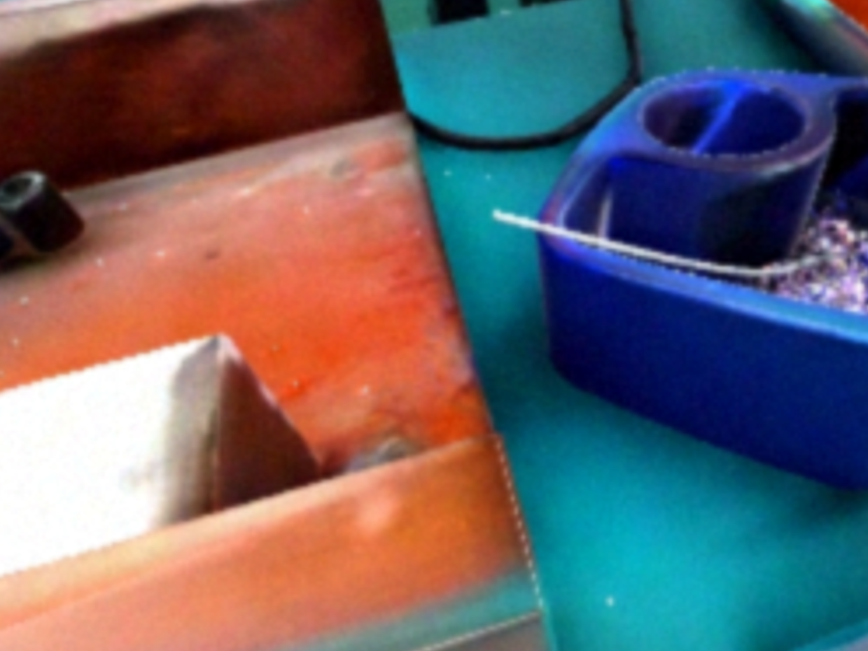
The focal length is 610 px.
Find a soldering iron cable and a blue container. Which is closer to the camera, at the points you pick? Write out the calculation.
Soldering iron cable: at (575, 124), depth ~ 18.5 cm
Blue container: at (761, 355), depth ~ 9.2 cm
Comparison: 9.2 < 18.5
Answer: blue container
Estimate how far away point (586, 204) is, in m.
0.120
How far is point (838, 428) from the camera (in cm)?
9.6
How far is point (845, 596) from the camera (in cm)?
9.9
